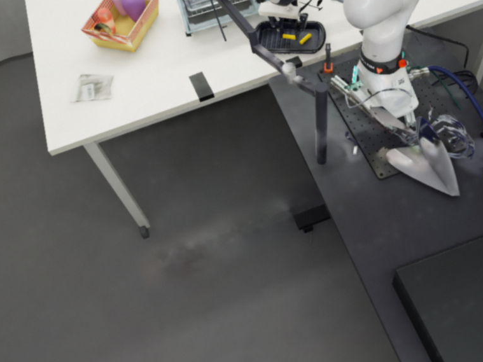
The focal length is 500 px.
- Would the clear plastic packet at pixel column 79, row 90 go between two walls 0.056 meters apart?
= No
